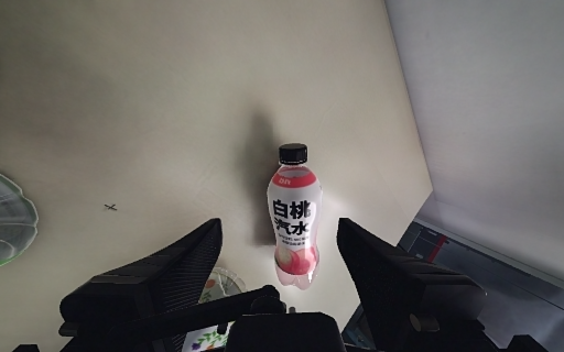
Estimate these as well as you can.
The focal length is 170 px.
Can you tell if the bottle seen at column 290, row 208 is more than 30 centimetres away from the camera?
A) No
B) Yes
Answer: A
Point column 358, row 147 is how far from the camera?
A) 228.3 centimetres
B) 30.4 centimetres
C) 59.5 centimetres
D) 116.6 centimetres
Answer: B
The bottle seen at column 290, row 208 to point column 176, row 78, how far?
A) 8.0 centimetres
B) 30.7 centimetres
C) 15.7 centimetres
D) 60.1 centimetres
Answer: C
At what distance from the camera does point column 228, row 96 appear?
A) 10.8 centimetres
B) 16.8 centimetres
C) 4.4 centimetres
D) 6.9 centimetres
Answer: B
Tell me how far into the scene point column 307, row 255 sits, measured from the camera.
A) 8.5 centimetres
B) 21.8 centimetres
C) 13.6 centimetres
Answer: B
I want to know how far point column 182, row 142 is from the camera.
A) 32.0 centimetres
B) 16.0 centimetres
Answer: B
